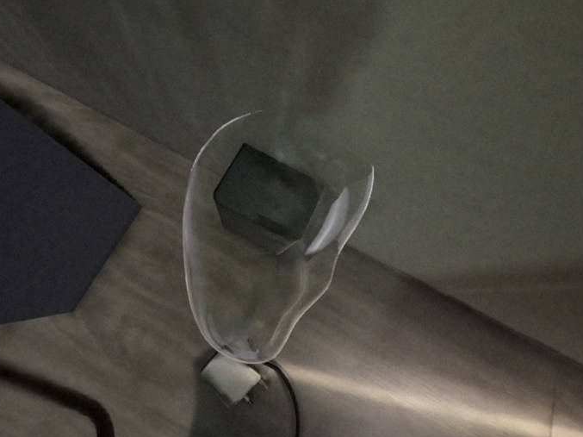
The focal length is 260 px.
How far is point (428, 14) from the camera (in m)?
0.095
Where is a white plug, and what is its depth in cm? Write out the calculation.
Pixel: (239, 378)
Opposite edges: (211, 356), (247, 393)
Size in pixels = √((247 − 211)² + (393 − 356)²) = 52 px
True size ≈ 5.3 cm
Distance = focal length × true size / size in pixels = 260 × 5.3 / 52 = 26.5 cm
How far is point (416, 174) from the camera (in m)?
0.174
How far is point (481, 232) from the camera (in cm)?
19.5
